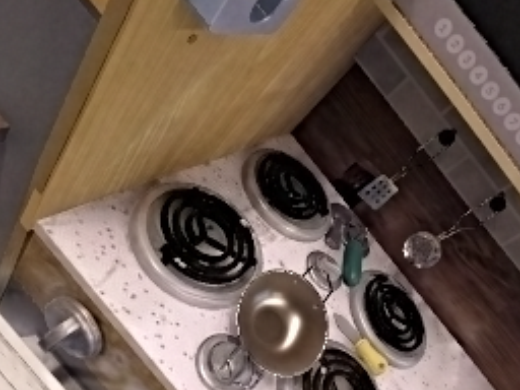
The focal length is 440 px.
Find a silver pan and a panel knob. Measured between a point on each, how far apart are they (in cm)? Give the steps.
Silver pan: at (279, 323), depth ≈ 42.7 cm
Panel knob: at (70, 332), depth ≈ 34.2 cm
Difference in the image plane ≈ 15.4 cm
Depth difference = 42.7 - 34.2 = 8.5 cm
Distance = √(difference in the image plane² + depth difference²) = √(15.4² + 8.5²) = 17.6 cm
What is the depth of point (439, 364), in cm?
59.8
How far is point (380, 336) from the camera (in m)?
0.52
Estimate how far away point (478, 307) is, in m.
0.62
